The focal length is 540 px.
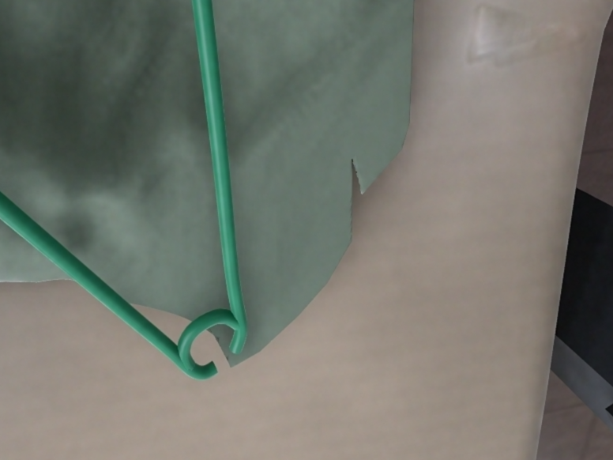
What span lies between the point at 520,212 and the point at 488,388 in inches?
5.77

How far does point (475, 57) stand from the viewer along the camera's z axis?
30.8 cm

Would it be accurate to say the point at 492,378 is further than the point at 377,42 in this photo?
Yes

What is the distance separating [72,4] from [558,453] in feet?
4.62

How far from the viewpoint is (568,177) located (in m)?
0.37

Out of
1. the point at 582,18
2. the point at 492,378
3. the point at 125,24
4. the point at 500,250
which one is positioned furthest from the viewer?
the point at 492,378

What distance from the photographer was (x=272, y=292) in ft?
0.95

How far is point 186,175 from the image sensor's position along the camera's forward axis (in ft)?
0.86

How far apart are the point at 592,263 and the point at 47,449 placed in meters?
0.50

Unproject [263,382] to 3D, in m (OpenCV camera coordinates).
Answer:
(-0.030, 0.107, 0.376)

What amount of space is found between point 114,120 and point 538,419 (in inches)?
16.18

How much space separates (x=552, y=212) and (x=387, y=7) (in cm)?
20.0

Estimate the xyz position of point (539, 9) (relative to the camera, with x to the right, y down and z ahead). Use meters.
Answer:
(0.128, -0.121, 0.303)

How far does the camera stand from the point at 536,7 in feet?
0.99

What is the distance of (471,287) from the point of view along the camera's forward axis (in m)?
0.38

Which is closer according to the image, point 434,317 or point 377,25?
point 377,25

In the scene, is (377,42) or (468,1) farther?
(468,1)

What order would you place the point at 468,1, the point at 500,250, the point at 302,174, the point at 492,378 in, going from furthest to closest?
the point at 492,378, the point at 500,250, the point at 468,1, the point at 302,174

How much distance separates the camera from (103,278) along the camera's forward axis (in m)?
0.27

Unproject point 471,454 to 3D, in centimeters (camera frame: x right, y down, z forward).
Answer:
(13.7, 18.6, 45.1)

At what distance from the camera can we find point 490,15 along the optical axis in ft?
0.98

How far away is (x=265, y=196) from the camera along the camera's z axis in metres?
0.27

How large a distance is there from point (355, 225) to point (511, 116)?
0.375 ft
